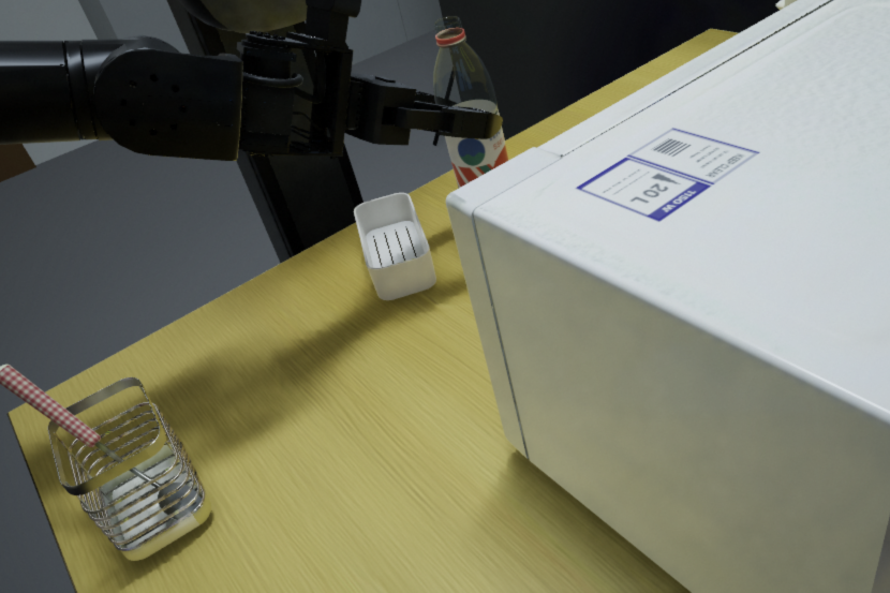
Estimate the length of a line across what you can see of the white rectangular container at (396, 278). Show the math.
Actual size ~ 7.3 cm
Opposite edges: (363, 255), (425, 236)
Apparent size = sqrt((425 - 363)**2 + (255 - 236)**2) = 65 px
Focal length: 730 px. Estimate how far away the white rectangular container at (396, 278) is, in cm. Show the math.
Depth = focal length * actual size / apparent size = 730 * 7.3 / 65 = 82.0 cm
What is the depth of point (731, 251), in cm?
36.4
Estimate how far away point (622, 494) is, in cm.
48.0
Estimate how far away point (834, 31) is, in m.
0.561
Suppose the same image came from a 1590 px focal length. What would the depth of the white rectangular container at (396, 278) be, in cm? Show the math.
Depth = focal length * actual size / apparent size = 1590 * 7.3 / 65 = 178.6 cm
